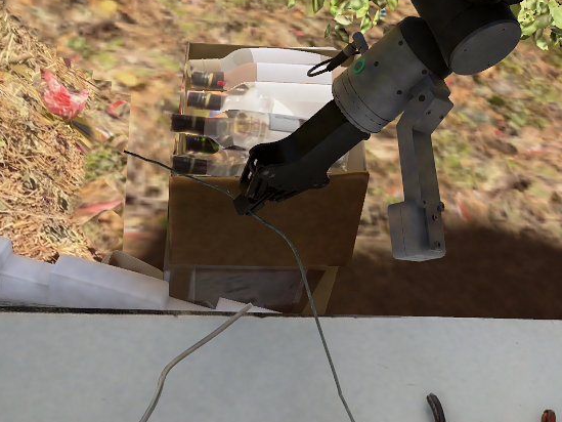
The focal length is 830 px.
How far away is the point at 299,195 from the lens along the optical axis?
140.5 centimetres

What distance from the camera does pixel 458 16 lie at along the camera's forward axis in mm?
603

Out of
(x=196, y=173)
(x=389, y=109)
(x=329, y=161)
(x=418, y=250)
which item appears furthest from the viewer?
(x=196, y=173)

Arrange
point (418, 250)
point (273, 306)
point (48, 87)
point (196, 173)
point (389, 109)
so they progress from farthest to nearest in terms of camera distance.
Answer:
point (48, 87)
point (273, 306)
point (196, 173)
point (389, 109)
point (418, 250)

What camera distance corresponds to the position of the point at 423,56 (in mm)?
627

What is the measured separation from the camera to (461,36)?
1.966 ft

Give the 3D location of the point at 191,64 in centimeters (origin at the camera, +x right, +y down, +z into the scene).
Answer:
(-17.0, -28.0, 158.4)

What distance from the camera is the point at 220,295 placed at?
5.285 feet

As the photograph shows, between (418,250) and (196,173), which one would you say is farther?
(196,173)

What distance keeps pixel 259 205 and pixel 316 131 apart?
0.336 feet

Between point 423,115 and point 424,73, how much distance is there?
3.2cm

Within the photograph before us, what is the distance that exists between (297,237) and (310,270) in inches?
5.77

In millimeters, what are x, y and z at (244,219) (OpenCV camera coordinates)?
(-63, 15, 1422)

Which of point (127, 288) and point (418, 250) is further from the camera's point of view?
point (127, 288)

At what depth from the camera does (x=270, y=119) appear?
1.417 m

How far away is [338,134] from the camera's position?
2.243 feet

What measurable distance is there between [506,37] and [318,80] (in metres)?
0.942

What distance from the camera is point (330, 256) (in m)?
1.492

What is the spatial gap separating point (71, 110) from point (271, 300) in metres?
0.673

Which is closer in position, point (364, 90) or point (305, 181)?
point (364, 90)

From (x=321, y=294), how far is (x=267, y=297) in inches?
4.24

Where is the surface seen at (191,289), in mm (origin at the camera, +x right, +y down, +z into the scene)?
(-171, 150, 1592)

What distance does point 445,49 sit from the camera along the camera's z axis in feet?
2.017
